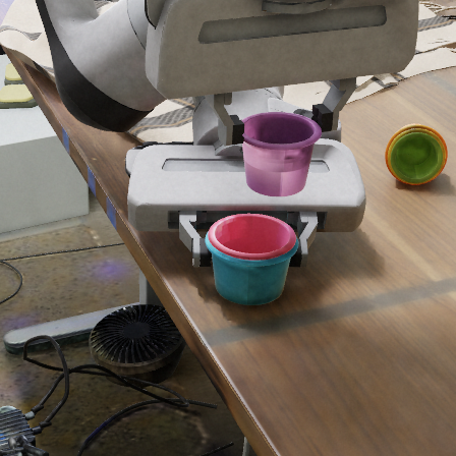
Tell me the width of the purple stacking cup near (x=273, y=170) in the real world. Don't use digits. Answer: Fifty-two millimetres
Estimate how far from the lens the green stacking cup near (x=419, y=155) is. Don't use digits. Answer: One thousand nine millimetres
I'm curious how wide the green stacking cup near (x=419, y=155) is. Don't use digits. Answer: Fifty millimetres
